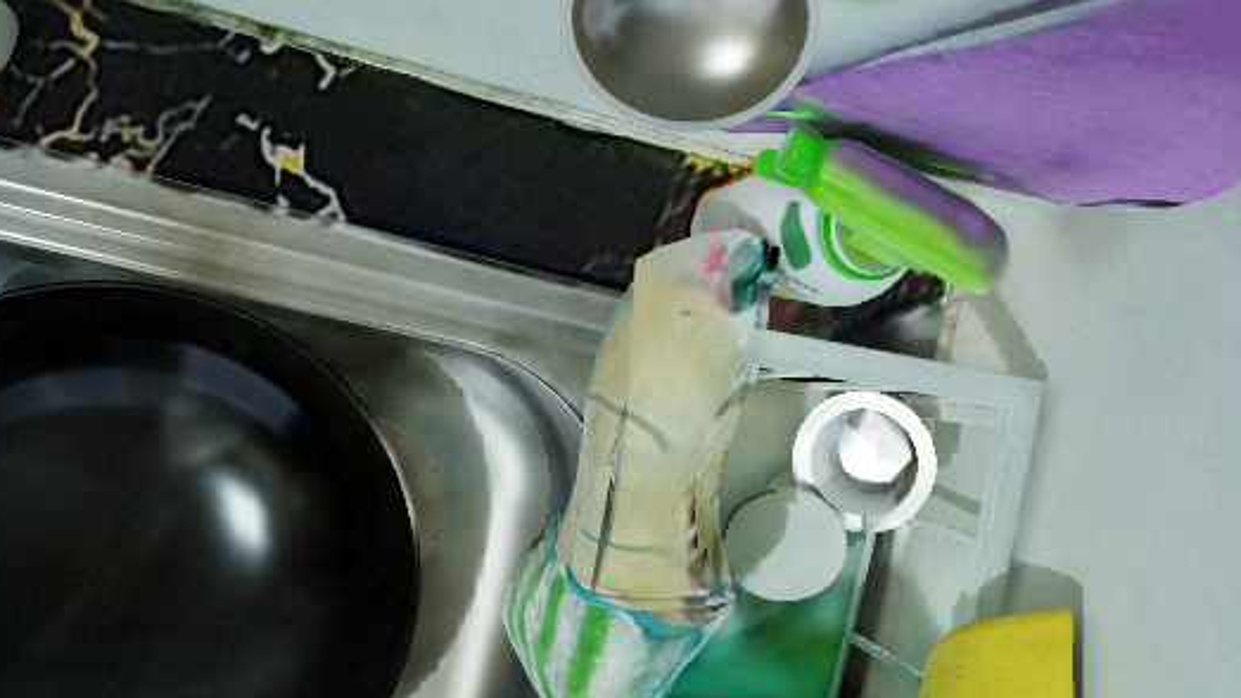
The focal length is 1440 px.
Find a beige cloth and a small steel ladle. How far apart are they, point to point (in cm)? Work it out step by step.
Beige cloth: pixel (708, 276), depth ≈ 58.7 cm
Small steel ladle: pixel (637, 15), depth ≈ 29.8 cm
Offset across the image ≈ 3.4 cm
Depth offset = 58.7 − 29.8 = 28.9 cm
Straight-line distance = √(offset across the image² + depth offset²) = √(3.4² + 28.9²) = 29.1 cm
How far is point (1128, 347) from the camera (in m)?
0.589
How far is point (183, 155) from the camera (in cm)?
64.1
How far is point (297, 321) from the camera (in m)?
0.804
